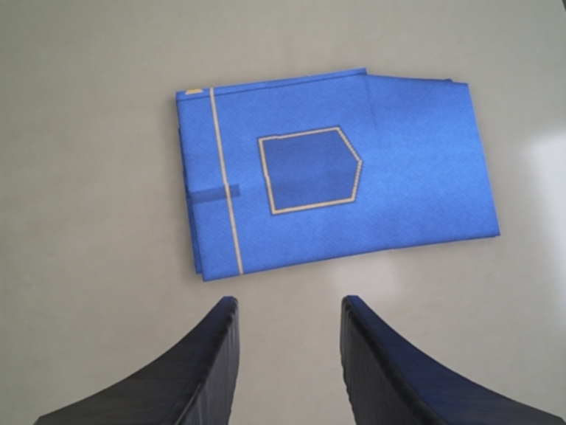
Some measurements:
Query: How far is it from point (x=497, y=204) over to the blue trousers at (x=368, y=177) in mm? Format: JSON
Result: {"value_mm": 119}
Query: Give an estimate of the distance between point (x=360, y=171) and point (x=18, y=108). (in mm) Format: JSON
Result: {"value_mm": 297}
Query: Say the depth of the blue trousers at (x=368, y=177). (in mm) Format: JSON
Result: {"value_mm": 295}
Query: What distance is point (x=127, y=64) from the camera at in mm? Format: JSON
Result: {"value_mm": 324}
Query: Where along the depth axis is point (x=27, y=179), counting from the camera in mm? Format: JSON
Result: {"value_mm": 308}
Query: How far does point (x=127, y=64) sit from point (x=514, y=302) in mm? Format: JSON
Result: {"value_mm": 389}
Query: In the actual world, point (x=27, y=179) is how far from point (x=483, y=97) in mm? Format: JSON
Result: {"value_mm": 401}
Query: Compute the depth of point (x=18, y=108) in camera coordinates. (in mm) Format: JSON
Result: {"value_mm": 316}
